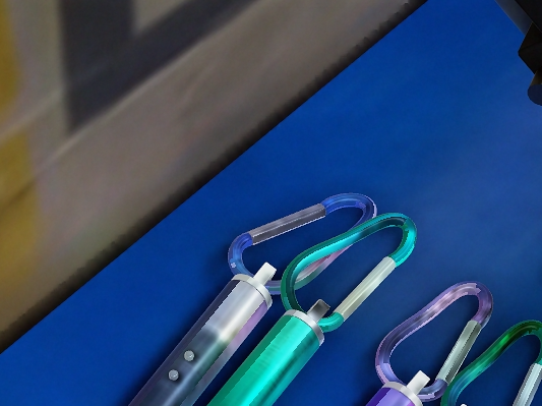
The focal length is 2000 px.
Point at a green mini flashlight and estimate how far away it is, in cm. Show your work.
Position in the image: (289, 338)
Endpoints: (256, 346), (293, 377)
Apparent size = √((293 − 256)² + (377 − 346)²) = 48 px
Physical size ≈ 1.3 cm
Depth = focal length × physical size / apparent size = 2000 × 1.3 / 48 = 54.2 cm
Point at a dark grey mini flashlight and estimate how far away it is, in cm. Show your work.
Position in the image: (222, 339)
Endpoints: (190, 328), (228, 359)
Apparent size = √((228 − 190)² + (359 − 328)²) = 49 px
Physical size ≈ 1.3 cm
Depth = focal length × physical size / apparent size = 2000 × 1.3 / 49 = 53.1 cm
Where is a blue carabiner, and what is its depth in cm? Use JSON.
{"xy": [320, 210], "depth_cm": 55.1}
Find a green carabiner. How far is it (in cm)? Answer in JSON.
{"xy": [342, 239], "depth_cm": 54.2}
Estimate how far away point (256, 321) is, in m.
0.528
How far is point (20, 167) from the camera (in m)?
0.511
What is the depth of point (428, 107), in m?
0.581
